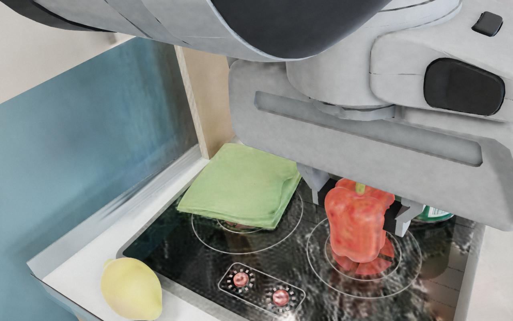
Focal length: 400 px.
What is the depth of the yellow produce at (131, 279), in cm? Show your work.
Real size ≈ 4.5 cm
Endpoints: (131, 258), (131, 319)
Size in pixels = 319 - 258 = 61 px
Depth = focal length * real size / size in pixels = 400 * 4.5 / 61 = 29.5 cm
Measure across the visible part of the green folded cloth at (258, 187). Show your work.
Real size ≈ 10.2 cm
Endpoints: (198, 175), (292, 195)
Size in pixels = sqrt((292 - 198)^2 + (195 - 175)^2) = 96 px
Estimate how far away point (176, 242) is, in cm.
35.8
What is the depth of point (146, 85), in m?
0.456
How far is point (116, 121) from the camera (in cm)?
43.2
